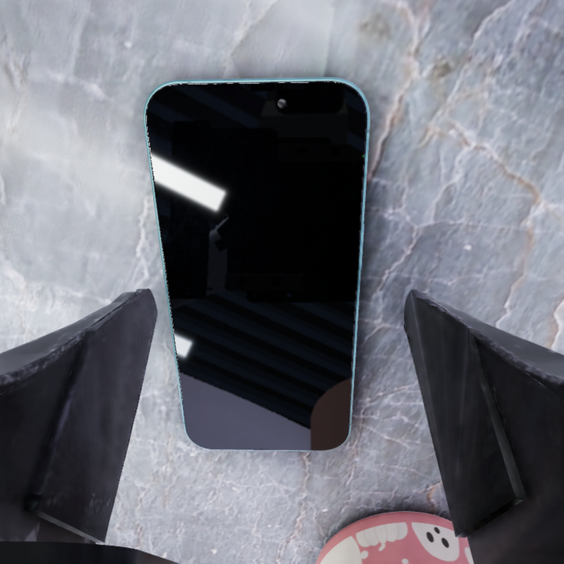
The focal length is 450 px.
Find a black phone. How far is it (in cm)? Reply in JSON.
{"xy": [245, 364], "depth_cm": 17.5}
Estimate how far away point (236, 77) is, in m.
0.145
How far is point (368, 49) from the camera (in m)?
0.141
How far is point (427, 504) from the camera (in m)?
0.216
